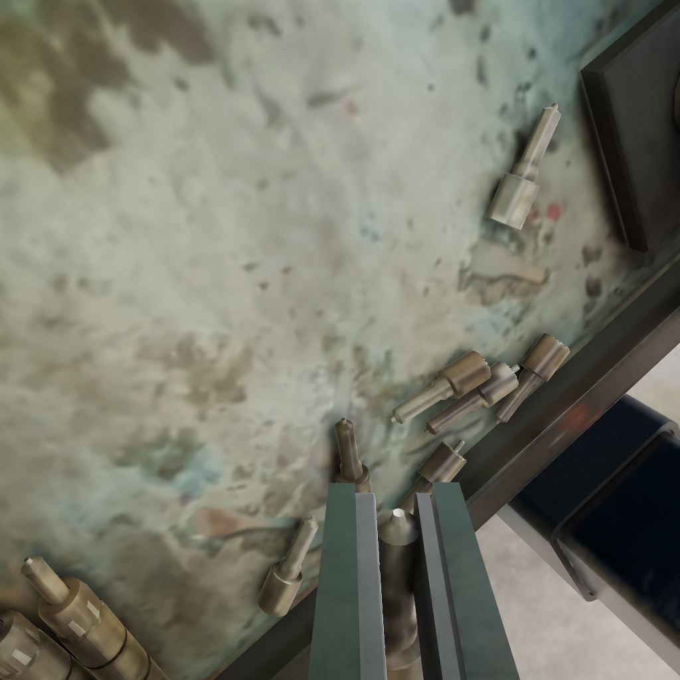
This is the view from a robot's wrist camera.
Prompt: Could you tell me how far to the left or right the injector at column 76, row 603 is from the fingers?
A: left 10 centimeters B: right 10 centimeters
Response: A: left 10 centimeters

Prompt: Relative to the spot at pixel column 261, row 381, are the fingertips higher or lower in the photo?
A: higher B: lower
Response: B: lower

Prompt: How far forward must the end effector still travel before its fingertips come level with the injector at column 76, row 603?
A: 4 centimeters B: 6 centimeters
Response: B: 6 centimeters

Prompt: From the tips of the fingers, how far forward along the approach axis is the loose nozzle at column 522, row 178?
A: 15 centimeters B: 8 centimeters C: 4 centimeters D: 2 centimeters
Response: A: 15 centimeters

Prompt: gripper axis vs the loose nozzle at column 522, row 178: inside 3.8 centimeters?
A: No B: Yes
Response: A: No

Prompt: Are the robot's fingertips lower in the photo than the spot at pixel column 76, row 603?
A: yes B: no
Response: B: no

